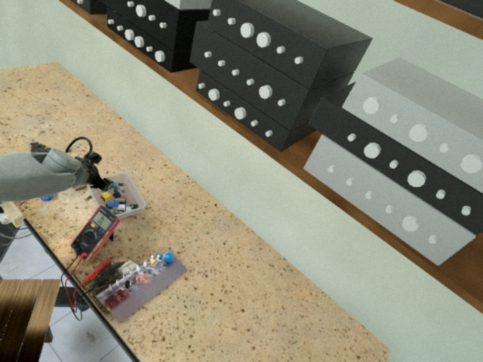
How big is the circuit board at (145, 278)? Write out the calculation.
Physical size ~ 27.1 cm
Endpoints: (107, 309), (175, 255)
Size in the image = sqrt((175 - 107)**2 + (309 - 255)**2) = 87 px
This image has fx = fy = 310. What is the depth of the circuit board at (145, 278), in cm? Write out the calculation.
Distance = focal length * physical size / size in the image = 310 * 27.1 / 87 = 96.6 cm
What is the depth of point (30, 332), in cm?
110.7
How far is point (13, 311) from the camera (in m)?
1.14
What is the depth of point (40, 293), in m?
1.21
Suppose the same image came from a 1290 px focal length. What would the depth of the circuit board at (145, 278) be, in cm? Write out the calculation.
Distance = focal length * physical size / size in the image = 1290 * 27.1 / 87 = 401.8 cm
